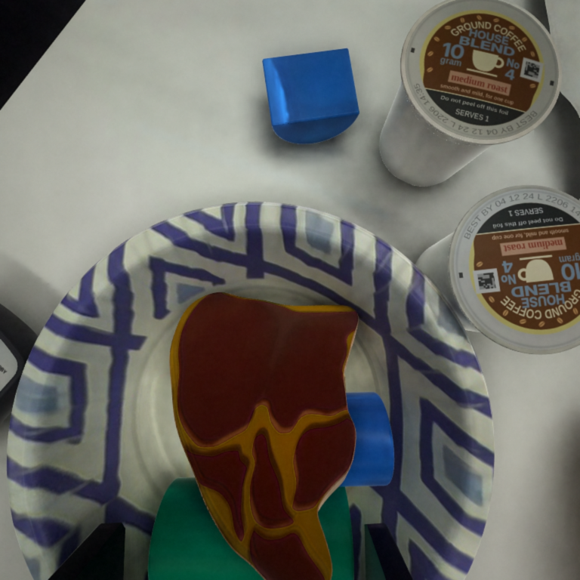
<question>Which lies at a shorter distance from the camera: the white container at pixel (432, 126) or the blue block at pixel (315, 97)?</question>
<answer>the white container</answer>
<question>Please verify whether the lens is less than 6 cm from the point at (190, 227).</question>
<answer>nope</answer>
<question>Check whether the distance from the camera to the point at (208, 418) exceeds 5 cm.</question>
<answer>yep</answer>
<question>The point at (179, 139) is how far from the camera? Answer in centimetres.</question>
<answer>14.0 cm</answer>
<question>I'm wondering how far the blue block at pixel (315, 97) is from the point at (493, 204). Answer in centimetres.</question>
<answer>7.9 cm</answer>
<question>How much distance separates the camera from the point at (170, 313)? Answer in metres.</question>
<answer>0.120 m</answer>
